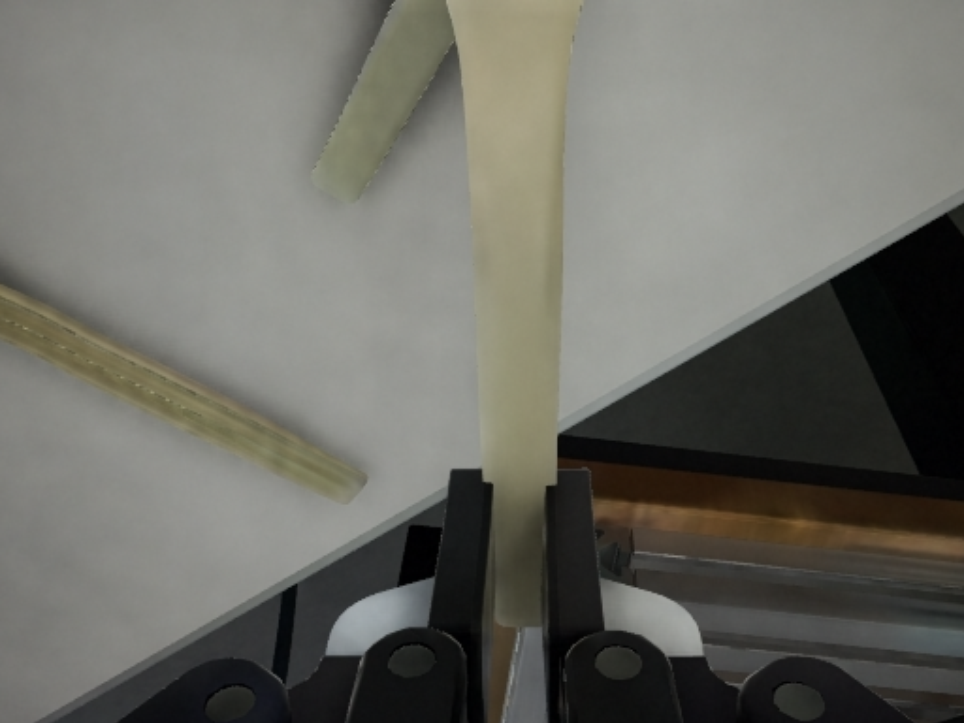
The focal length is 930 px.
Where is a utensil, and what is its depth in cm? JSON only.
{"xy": [343, 157], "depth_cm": 17.5}
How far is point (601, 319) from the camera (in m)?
0.197
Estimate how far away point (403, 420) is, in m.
0.215
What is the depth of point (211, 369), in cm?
20.9
